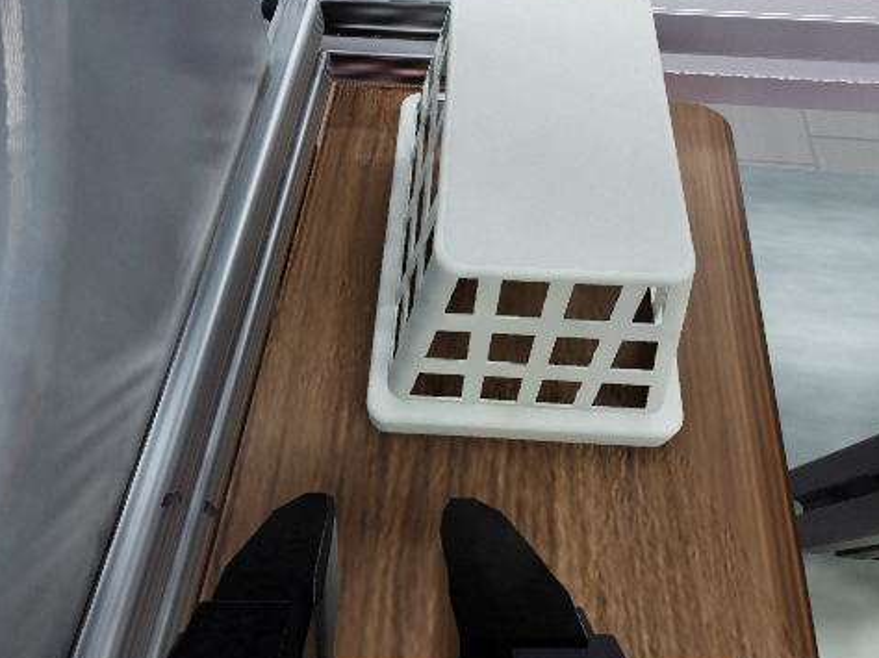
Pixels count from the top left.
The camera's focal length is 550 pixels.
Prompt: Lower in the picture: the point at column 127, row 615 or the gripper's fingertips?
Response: In the picture, the point at column 127, row 615 appears lower than the gripper's fingertips.

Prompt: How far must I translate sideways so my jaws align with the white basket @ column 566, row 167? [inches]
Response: Relative to the jaws, the side-to-side position of the white basket @ column 566, row 167 is 1.8 in right.

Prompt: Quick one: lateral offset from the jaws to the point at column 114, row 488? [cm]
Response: Relative to the jaws, the side-to-side position of the point at column 114, row 488 is 6.4 cm left.

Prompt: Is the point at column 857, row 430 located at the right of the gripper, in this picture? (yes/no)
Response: Yes.

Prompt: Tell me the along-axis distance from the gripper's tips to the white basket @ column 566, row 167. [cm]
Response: Depth-wise, along the approach, the white basket @ column 566, row 167 lies in front of the fingers by 4.3 cm.

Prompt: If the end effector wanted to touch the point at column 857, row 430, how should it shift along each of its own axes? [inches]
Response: Using the gripper's own axes, the move from the fingertips to the point at column 857, row 430 is 10.2 in right, 1.9 in down and 7.2 in forward.

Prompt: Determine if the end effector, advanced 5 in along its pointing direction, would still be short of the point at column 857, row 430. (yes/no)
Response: Yes.

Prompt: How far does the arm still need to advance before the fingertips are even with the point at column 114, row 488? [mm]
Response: The fingertips would draw level with the point at column 114, row 488 after a forward move of 12 mm.

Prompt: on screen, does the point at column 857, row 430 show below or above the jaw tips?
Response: The point at column 857, row 430 appears above the jaw tips in the 2D image.

